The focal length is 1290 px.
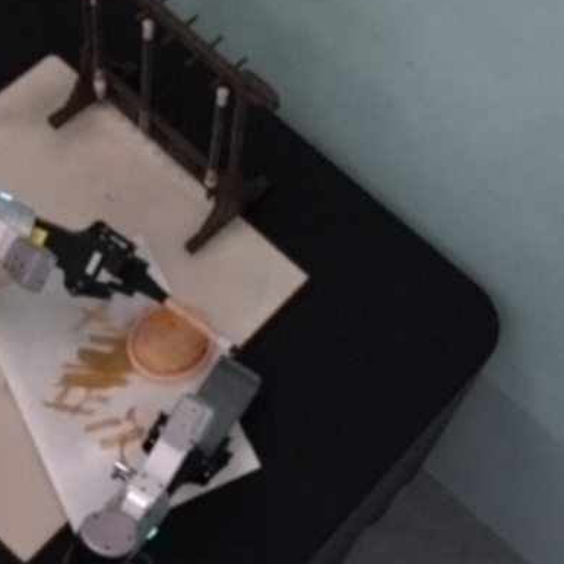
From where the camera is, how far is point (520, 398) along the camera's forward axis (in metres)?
1.912

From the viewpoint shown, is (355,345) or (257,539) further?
(355,345)

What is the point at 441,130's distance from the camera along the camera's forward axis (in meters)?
1.571

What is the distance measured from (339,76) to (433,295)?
0.318 meters

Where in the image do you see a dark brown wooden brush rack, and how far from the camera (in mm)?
(227, 200), 1653 mm

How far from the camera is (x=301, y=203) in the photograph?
1752 mm

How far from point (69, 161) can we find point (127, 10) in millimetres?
261

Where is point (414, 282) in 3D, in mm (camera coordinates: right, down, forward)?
(178, 1, 1721)

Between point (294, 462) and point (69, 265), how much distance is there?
37.3cm

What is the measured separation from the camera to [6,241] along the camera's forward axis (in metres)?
1.374

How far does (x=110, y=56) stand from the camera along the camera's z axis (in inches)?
71.53

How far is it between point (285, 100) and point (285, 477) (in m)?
0.538

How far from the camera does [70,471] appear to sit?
156.8 centimetres

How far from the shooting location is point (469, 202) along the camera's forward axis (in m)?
1.638

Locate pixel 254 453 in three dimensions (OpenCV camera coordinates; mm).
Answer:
(-32, 211, 1604)

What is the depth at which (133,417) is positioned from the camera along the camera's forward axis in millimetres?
1601
